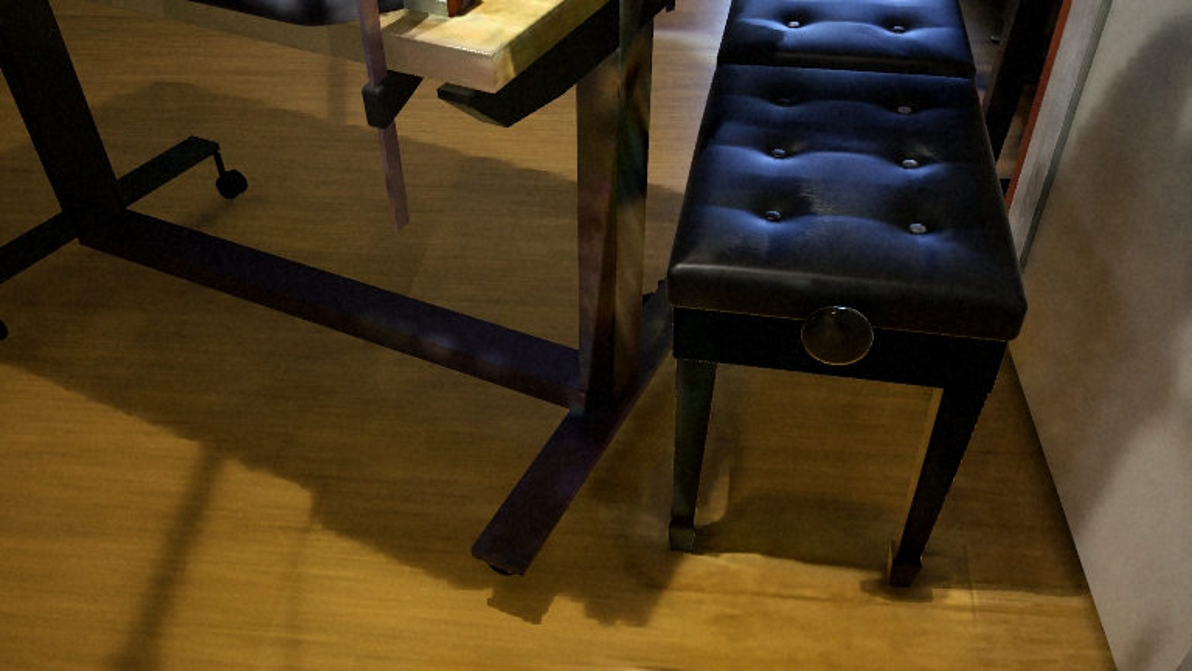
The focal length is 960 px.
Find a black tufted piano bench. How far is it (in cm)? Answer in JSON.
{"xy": [818, 182], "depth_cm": 106.3}
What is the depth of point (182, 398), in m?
1.529
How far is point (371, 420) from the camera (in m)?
1.481
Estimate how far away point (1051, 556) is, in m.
1.257
